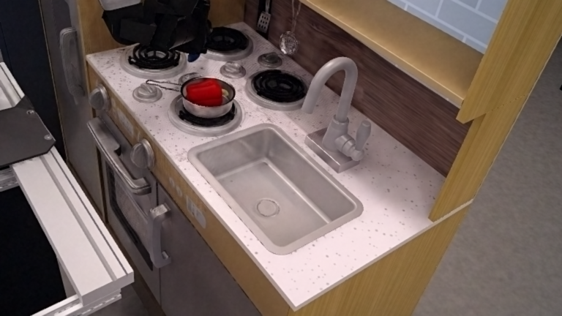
Looking through the camera, point (x=423, y=245) is about 833 millimeters away.
The scene depth at the panel knob at (x=140, y=154) is 903 millimeters.
Measured in 3D, the distance from the panel knob at (x=140, y=154) to point (x=7, y=243) is 273 millimeters.
From the lens, the grey hanging slotted turner at (x=267, y=14) is about 1068 millimeters away.
The depth of the silver hanging skimmer ladle at (x=285, y=42) is 1022 millimeters.
The scene depth at the silver metal saucepan at (x=202, y=110) is 875 millimeters.
